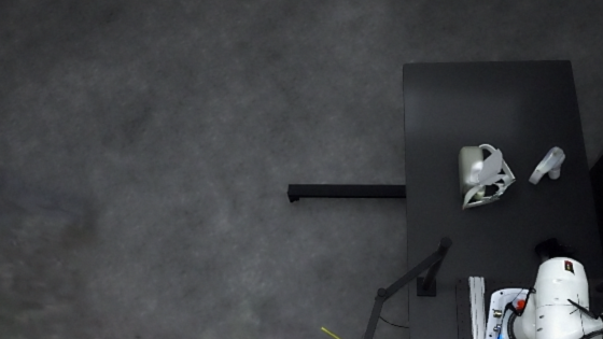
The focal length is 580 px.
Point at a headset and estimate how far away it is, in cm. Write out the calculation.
Location: (477, 172)
Opposite edges: (459, 179), (511, 173)
Apparent size = √((511 - 459)² + (179 - 173)²) = 52 px
Real size ≈ 17.5 cm
Distance from the camera = focal length · real size / apparent size = 580 · 17.5 / 52 = 195.2 cm
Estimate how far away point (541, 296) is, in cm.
131.9
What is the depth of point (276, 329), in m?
2.642
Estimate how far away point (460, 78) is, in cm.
202.0
